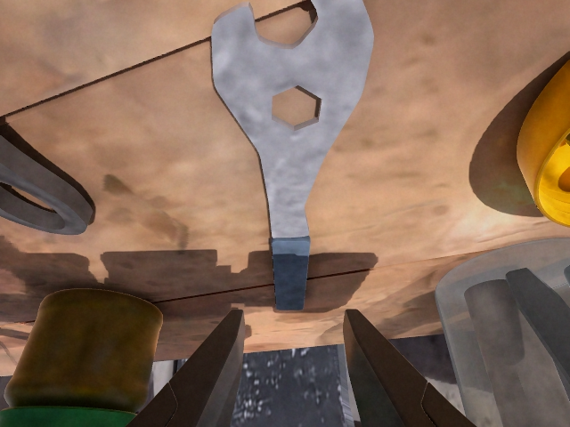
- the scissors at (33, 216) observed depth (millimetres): 138
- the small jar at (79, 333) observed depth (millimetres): 192
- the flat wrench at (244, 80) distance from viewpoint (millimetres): 93
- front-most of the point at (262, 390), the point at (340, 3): point at (340, 3)
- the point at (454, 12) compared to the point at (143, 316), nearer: point at (454, 12)
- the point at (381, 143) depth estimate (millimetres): 116
